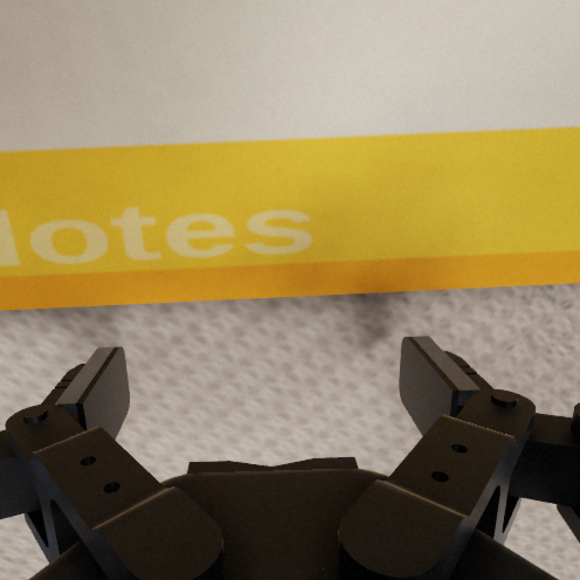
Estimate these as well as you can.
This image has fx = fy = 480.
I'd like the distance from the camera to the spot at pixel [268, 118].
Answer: 12.8 cm
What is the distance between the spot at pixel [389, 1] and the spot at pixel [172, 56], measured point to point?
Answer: 5.5 cm
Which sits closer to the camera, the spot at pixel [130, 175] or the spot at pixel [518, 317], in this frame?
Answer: the spot at pixel [130, 175]
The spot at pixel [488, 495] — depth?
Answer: 7.5 cm
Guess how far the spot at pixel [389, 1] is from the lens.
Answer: 12.0 cm
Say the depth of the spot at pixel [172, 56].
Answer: 11.9 cm
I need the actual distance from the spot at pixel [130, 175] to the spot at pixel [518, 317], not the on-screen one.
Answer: 13.6 cm
